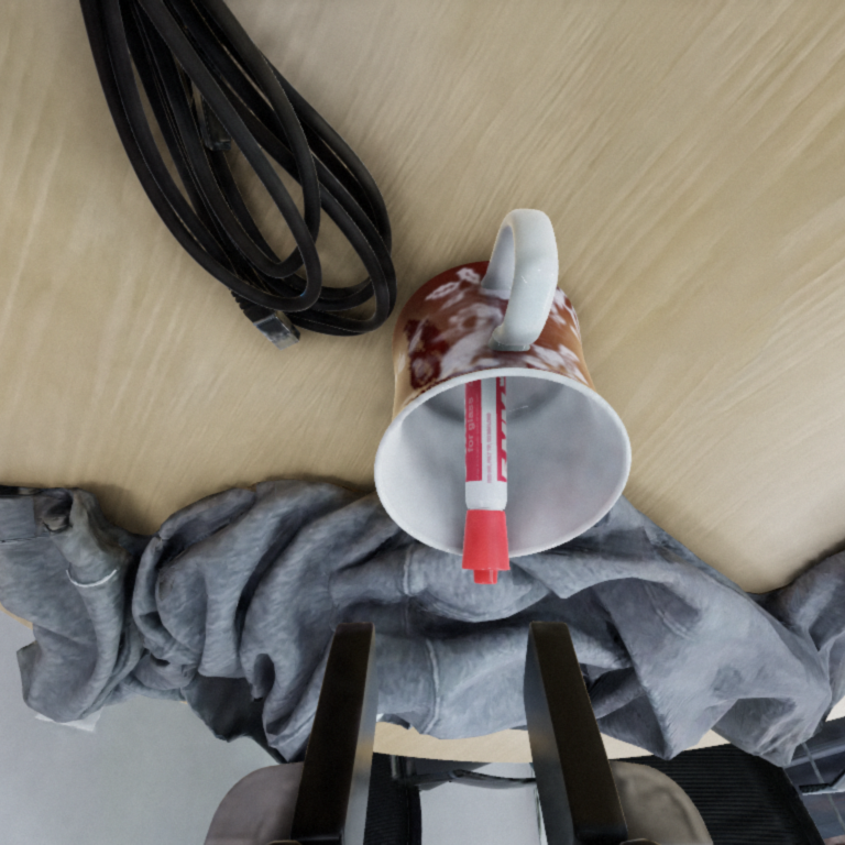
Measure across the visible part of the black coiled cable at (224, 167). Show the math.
Actual span ~ 6.8 cm
Edges: (162, 221), (304, 98)
Span in the image = sqrt((304 - 162)**2 + (221 - 98)**2) = 188 px
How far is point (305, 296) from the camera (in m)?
0.196
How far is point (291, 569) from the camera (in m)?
0.288
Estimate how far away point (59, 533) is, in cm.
28.8
